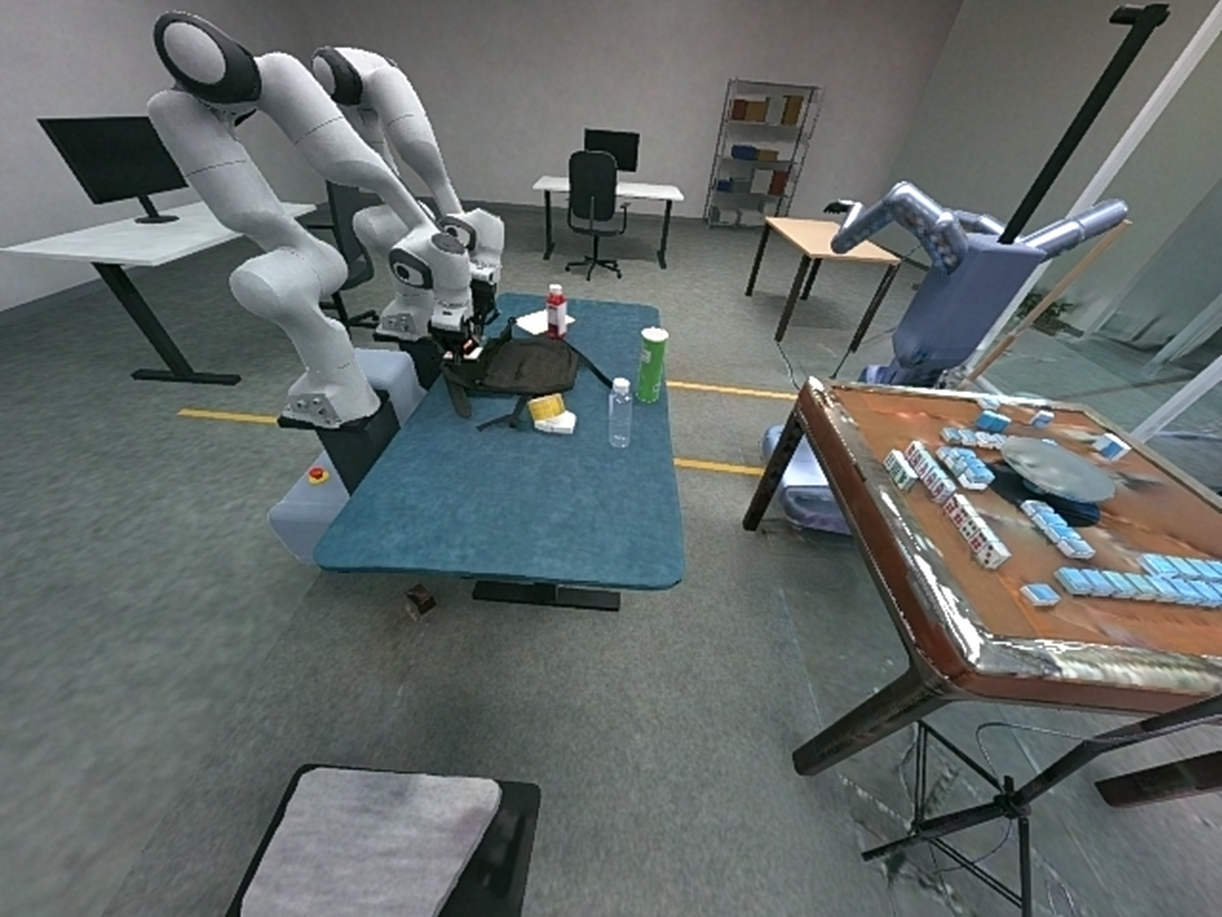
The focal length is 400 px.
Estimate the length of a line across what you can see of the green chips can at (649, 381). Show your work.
True size ≈ 18.7 cm
Endpoints: (647, 403), (654, 342)
Size in the image = √((654 - 647)² + (403 - 342)²) = 61 px
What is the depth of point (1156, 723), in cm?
62.6
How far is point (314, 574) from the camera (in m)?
1.570
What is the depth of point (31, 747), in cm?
112.3
